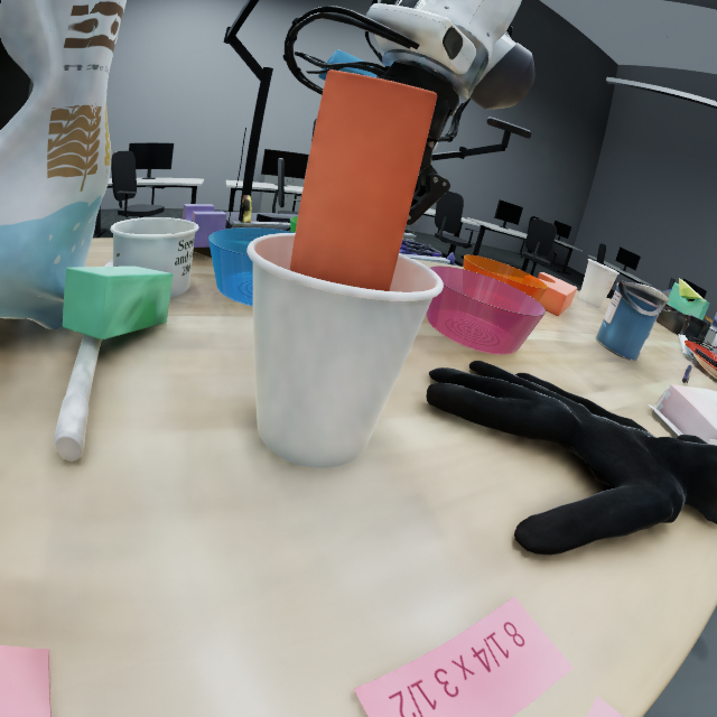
Q1. What's the length of the vector from the spot at pixel <356, 64> to the black glove at <670, 466>?
(A) 0.386 m (B) 0.194 m (C) 0.766 m (D) 1.521 m
A1. (A) 0.386 m

Q2. is the white marker at <68, 429> behind the pink paper note at <494, 664> depth-wise
(A) Yes (B) No
A2. (A) Yes

Q3. Pick the farther one: the orange block at <363, 243> or the pink bowl at <490, 325>.
(A) the orange block (B) the pink bowl
A3. (B) the pink bowl

Q4. What is the depth value of the black glove at <670, 466>?
(A) 0.166 m (B) 0.078 m
A4. (A) 0.166 m

Q5. What's nearer the camera in this picture, the spot at pixel <445, 22> or the spot at pixel <376, 645>?
(A) the spot at pixel <376, 645> (B) the spot at pixel <445, 22>
A5. (A) the spot at pixel <376, 645>

